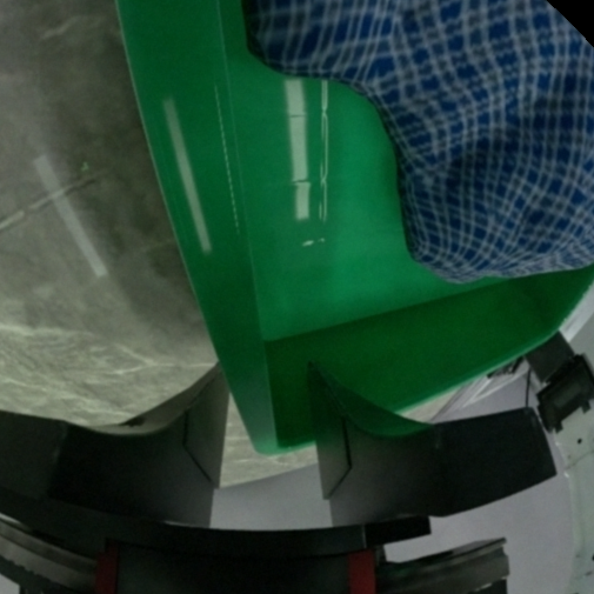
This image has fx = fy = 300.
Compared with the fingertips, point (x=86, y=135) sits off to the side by 5.8 cm to the left.
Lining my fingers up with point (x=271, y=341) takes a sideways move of 0.2 cm to the right.
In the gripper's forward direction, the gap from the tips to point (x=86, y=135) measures 1.2 cm.
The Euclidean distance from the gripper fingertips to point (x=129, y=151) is 10.6 cm.
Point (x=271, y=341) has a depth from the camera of 16.9 cm.
